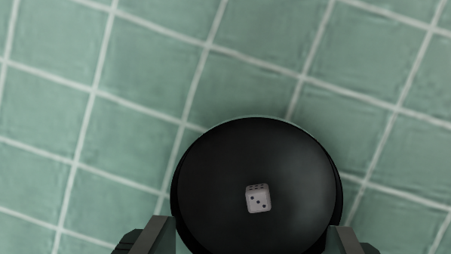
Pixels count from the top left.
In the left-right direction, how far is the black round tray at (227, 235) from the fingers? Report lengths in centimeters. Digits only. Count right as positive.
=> -1.4
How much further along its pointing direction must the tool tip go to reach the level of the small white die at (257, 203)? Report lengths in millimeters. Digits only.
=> 79
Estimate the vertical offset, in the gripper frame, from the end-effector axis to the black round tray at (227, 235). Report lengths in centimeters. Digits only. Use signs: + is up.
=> -3.4
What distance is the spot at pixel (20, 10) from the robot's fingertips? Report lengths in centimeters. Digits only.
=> 16.5
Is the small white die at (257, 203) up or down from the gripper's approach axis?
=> down
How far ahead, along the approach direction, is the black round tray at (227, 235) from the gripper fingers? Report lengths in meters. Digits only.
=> 0.091
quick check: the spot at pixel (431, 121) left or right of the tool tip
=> right
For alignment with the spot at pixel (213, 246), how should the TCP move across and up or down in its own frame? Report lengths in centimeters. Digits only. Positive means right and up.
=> (-2.1, -4.0)
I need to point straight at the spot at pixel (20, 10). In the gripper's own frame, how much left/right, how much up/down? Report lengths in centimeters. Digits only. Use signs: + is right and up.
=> (-11.1, 7.7)
